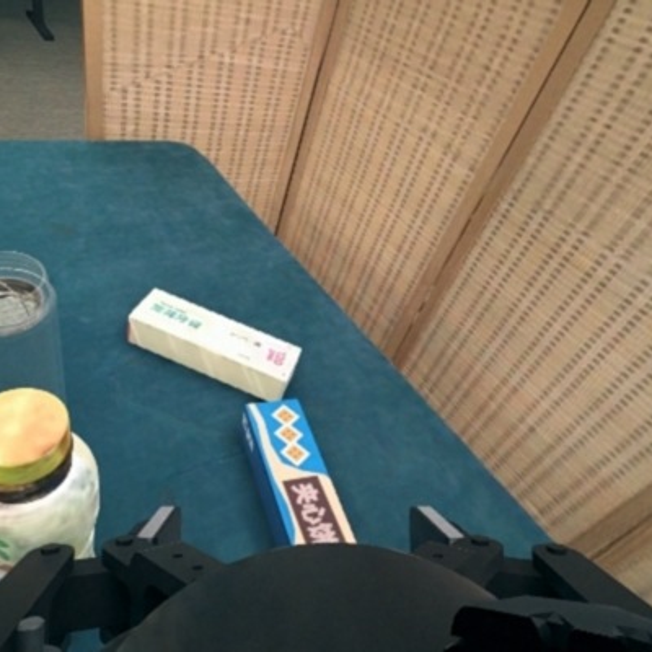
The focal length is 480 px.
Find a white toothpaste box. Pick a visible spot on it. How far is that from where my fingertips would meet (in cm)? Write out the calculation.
Where the fingertips would meet: at (294, 528), depth ≈ 18.6 cm
White toothpaste box: at (261, 377), depth ≈ 51.4 cm
Ahead = object depth - fingertip depth = 51.4 - 18.6 = 32.8 cm
Right of the fingertips ≈ -2.1 cm
Down from the fingertips ≈ -2.3 cm
Straight-line distance = sqrt(ahead^2 + right^2 + down^2) = sqrt(32.8^2 + (-2.1)^2 + (-2.3)^2) = 32.9 cm
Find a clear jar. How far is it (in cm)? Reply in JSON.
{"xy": [7, 333], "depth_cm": 30.5}
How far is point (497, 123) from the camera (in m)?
0.78
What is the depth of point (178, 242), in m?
0.72
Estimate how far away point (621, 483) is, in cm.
72.2
